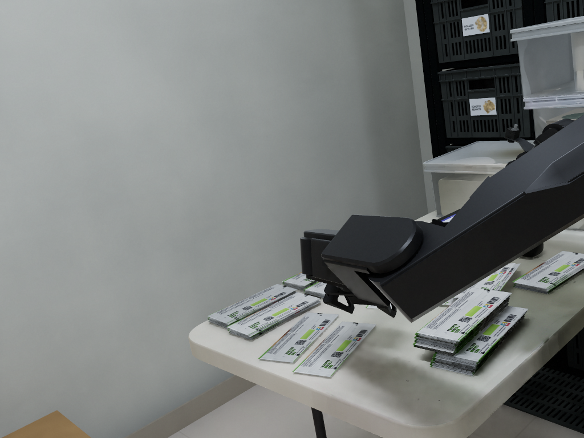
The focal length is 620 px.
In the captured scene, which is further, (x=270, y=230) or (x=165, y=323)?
(x=270, y=230)

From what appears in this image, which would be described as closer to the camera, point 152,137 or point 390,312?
point 390,312

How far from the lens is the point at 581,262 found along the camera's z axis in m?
1.358

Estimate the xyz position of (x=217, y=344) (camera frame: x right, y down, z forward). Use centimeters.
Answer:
(-15.6, 26.3, 130.0)

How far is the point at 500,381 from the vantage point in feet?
3.259

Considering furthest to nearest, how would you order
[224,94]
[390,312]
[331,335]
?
[224,94] → [331,335] → [390,312]

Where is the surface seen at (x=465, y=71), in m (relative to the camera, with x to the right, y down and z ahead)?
(0.640, -0.545, 2.296)

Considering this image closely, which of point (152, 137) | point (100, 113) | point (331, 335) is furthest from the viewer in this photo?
point (152, 137)

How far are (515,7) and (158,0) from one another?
123.8 cm

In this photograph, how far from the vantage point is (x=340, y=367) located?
44.15 inches

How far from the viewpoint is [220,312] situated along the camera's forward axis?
4.665 feet

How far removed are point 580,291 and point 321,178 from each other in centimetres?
167.4

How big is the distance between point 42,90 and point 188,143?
1.846 feet

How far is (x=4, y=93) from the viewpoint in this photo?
190.6cm

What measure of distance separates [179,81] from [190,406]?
49.38 inches

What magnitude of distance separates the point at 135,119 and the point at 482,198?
1.702 meters

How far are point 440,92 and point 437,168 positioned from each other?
26.82 inches

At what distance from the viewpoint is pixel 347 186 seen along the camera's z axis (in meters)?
2.951

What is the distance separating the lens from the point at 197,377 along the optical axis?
2466 millimetres

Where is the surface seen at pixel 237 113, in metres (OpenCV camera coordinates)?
(-0.219, -0.425, 2.493)

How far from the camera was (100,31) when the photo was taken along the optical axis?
2089 mm

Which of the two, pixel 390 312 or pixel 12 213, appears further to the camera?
pixel 12 213

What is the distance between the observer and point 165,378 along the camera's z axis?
2.369 meters
